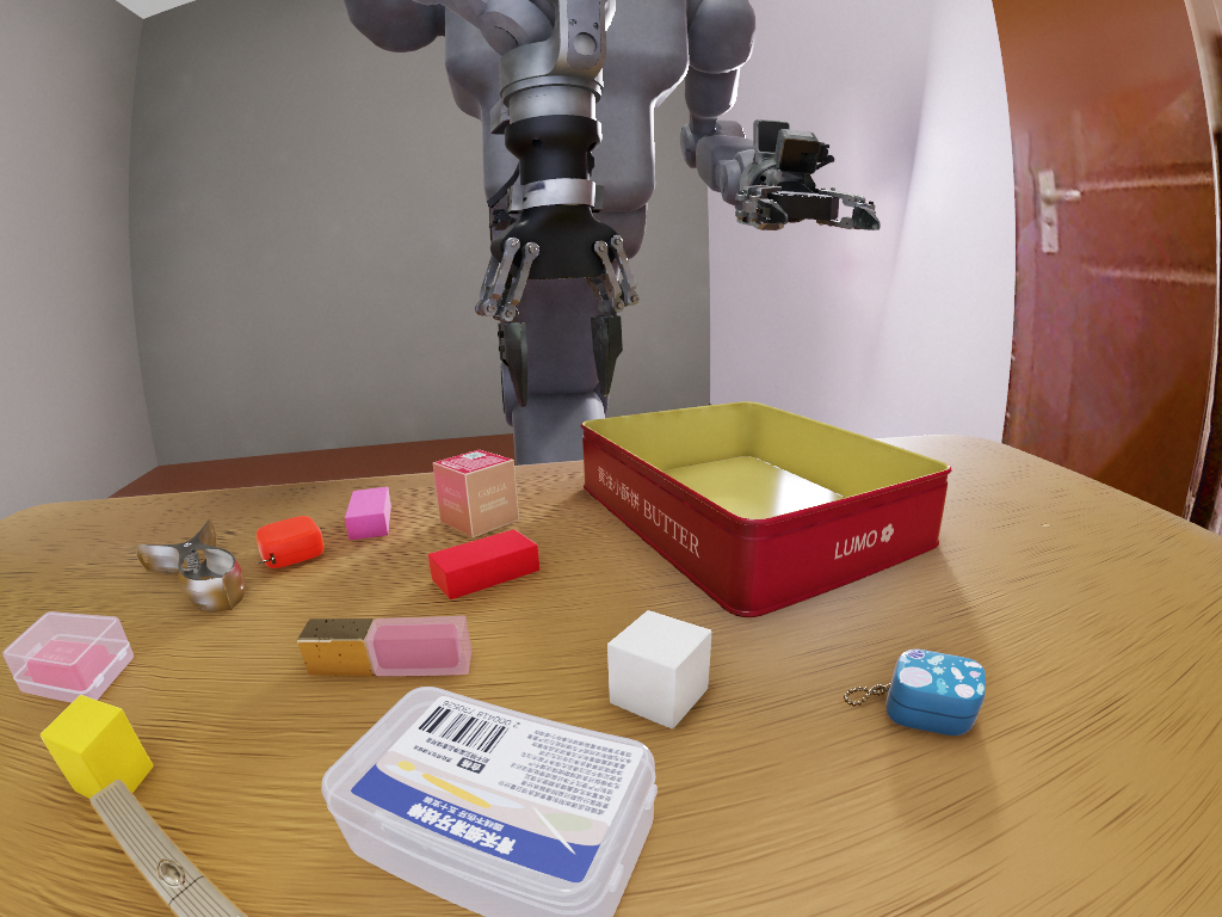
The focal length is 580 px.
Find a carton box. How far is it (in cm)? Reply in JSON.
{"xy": [491, 479], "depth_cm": 39.3}
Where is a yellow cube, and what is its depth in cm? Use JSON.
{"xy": [80, 730], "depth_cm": 13.5}
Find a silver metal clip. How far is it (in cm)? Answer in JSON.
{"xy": [198, 598], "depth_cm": 27.8}
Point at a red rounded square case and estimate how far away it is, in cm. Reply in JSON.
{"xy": [294, 541], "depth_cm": 34.2}
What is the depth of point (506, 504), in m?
0.407
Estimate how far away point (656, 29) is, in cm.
55.4
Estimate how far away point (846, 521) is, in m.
0.294
